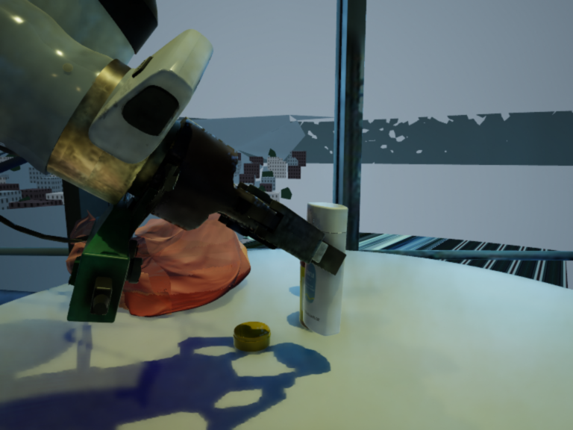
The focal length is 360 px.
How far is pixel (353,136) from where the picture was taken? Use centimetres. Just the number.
121.2
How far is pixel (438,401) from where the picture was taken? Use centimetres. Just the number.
30.0
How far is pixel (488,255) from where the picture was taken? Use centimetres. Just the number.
129.2
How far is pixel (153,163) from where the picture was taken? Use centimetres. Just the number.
23.6
